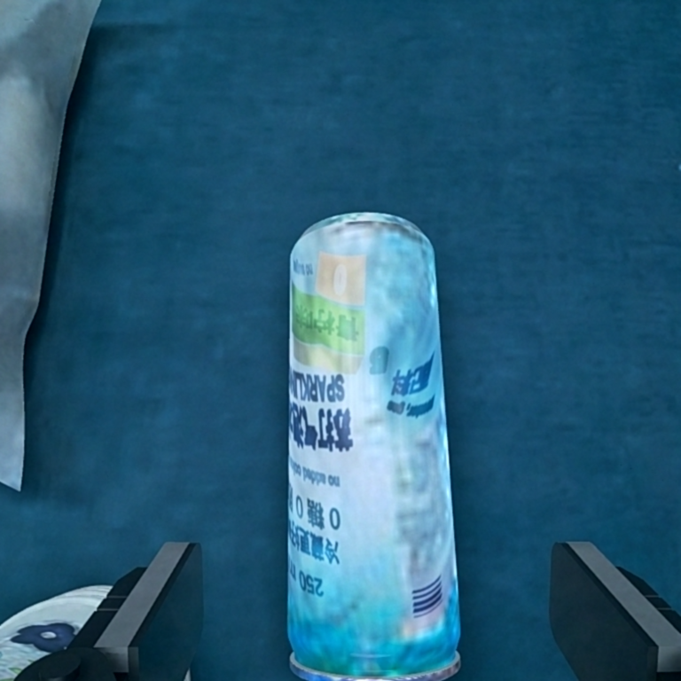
**Question:** to reach the surface at <13, 301> do the jaws go right? Return a boolean.
**Answer:** False

**Question:** Vertically, in the gripper's view, how far is the light blue drink can from the jaws' center line? Use a full sentence.
**Answer:** In the end effector frame, the vertical misalignment between the approach axis and the light blue drink can is 1.0 in up.

**Question:** What is the Euclidean distance from the gripper fingertips to the surface at <554, 354>? Use a full sentence.
**Answer:** The Euclidean distance from the gripper fingertips to the surface at <554, 354> is 5.7 in.

**Question:** Camera distance of the light blue drink can? Use a full sentence.
**Answer:** Seen from the camera, the light blue drink can lies at a depth of 6.8 in.

**Question:** Going 8 in along the direction the fingers point: short of the surface at <13, 301> still? Return a boolean.
**Answer:** False

